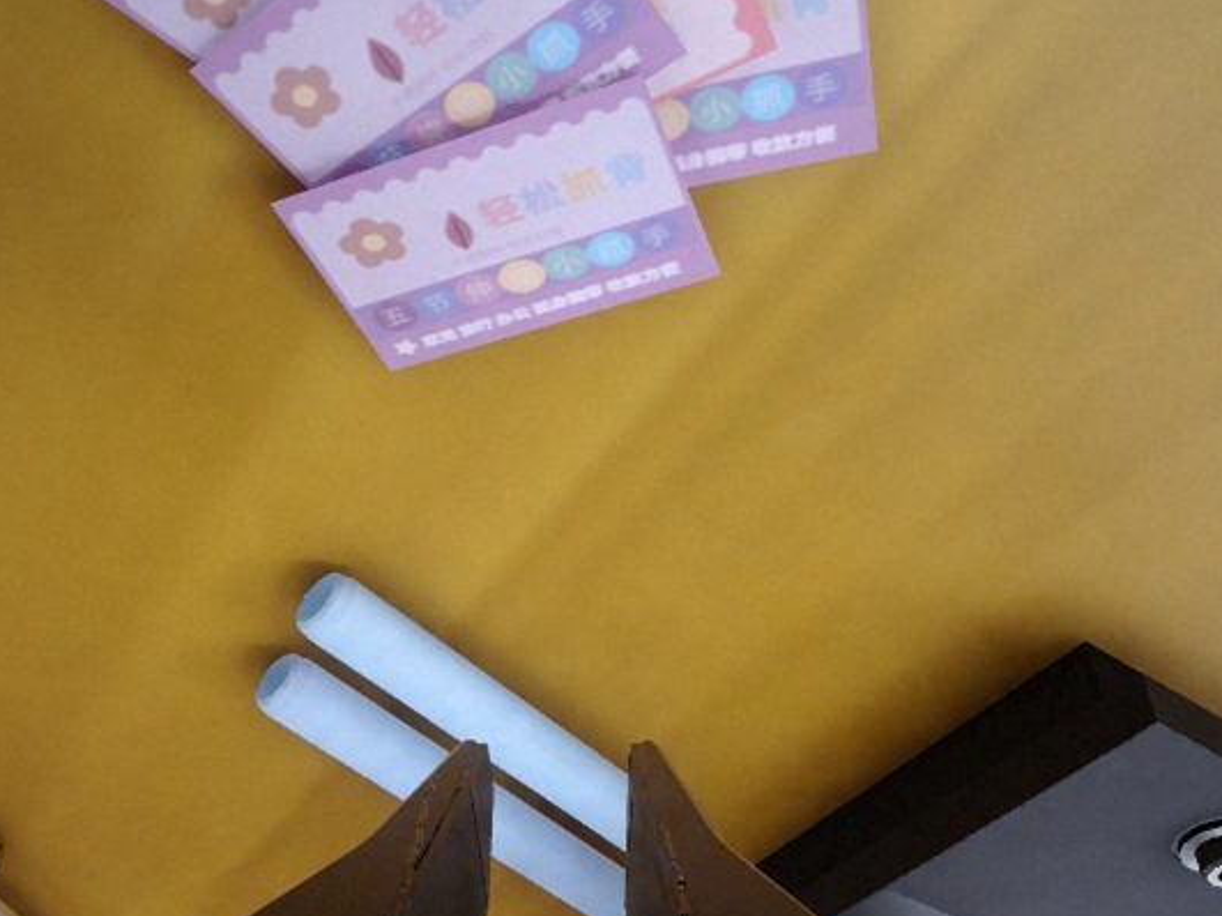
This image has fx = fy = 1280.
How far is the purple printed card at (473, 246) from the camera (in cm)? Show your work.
True size ≈ 5.3 cm
Endpoints: (336, 294), (680, 174)
Apparent size = sqrt((680 - 336)^2 + (294 - 174)^2) = 364 px
Depth = focal length * true size / apparent size = 1280 * 5.3 / 364 = 18.6 cm
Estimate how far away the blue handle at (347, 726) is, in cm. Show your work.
True size ≈ 1.3 cm
Endpoints: (329, 754), (367, 697)
Apparent size = sqrt((367 - 329)^2 + (754 - 697)^2) = 69 px
Depth = focal length * true size / apparent size = 1280 * 1.3 / 69 = 24.1 cm
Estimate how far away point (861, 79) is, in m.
0.161
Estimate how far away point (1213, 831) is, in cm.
22.6
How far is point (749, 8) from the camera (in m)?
0.154
